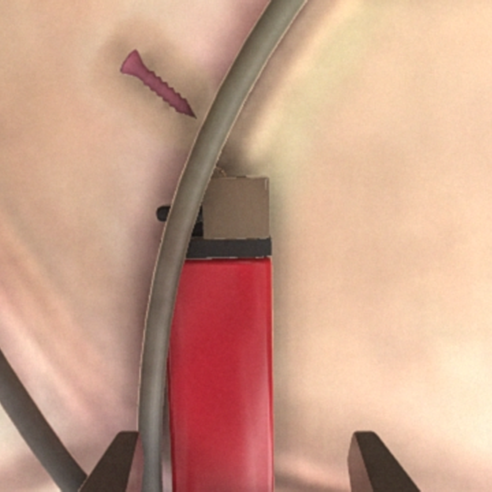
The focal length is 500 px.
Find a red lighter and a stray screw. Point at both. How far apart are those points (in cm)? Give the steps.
Red lighter: at (234, 368), depth ≈ 10.7 cm
Stray screw: at (163, 89), depth ≈ 10.4 cm
Difference across the image ≈ 6.1 cm
Depth difference = 10.7 - 10.4 = 0.3 cm
Straight-line distance = √(difference across the image² + depth difference²) = √(6.1² + 0.3²) = 6.1 cm
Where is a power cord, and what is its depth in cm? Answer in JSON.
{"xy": [15, 399], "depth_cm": 10.1}
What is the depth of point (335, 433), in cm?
12.1
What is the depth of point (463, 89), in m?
0.107
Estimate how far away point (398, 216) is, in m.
0.112
